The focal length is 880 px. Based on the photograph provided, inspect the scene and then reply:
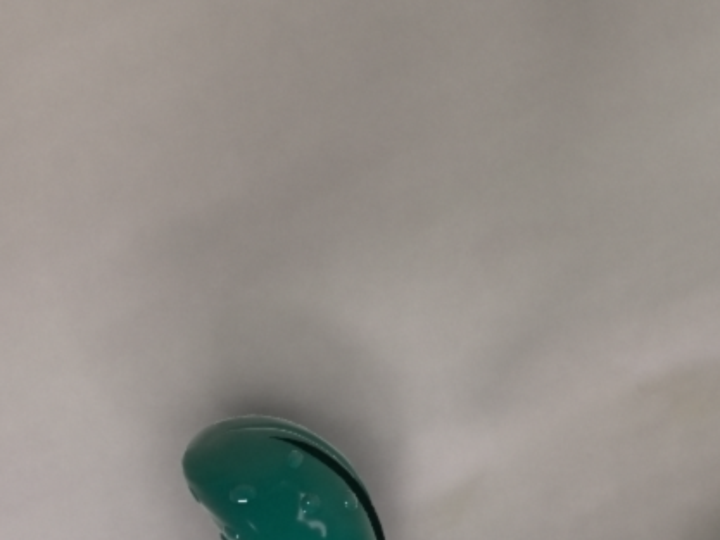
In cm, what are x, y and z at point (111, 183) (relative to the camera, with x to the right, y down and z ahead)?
(-3.6, -1.2, 12.3)

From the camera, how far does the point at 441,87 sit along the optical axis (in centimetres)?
12.2

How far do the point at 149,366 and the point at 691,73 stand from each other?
9.4 cm

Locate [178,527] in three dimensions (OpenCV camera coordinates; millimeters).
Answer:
(-30, 43, 141)

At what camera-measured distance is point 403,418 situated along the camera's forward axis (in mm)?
138

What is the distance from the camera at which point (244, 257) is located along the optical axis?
12.8 centimetres

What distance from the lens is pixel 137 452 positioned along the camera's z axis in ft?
0.449

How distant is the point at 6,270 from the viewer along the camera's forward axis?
0.126 metres

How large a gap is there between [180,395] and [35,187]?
0.128ft

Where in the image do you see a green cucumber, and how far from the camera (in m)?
[313, 499], 0.115 m

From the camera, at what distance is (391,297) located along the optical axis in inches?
5.18

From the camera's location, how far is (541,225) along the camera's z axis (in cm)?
13.0

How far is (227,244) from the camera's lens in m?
0.127
